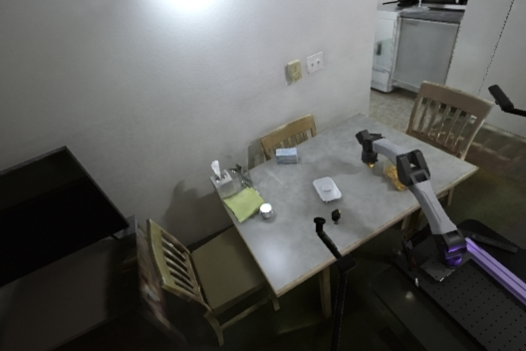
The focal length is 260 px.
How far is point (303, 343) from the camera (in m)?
1.547
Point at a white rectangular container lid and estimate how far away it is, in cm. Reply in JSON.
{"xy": [326, 184], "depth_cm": 141.4}
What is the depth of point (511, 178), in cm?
198.3
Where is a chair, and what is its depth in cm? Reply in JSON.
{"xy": [455, 99], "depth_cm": 159.8}
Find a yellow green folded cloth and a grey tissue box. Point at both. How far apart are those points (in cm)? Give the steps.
Yellow green folded cloth: at (248, 201), depth ≈ 148.5 cm
Grey tissue box: at (227, 191), depth ≈ 155.3 cm
Offset across the image ≈ 13.0 cm
Depth offset = 155.3 - 148.5 = 6.8 cm
Distance = sqrt(offset across the image^2 + depth offset^2) = sqrt(13.0^2 + 6.8^2) = 14.7 cm
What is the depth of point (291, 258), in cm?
119.3
